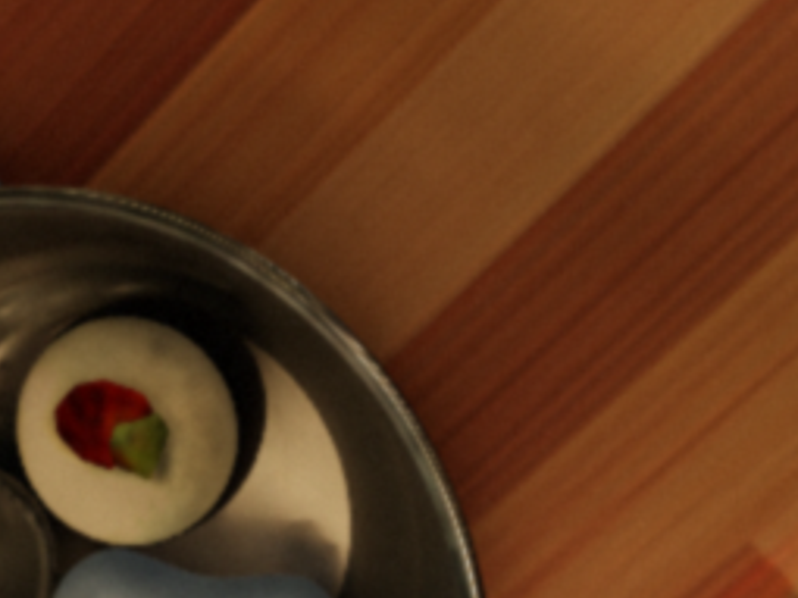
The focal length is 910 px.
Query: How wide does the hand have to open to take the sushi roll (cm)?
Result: 3.7
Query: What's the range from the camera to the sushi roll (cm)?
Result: 12.8
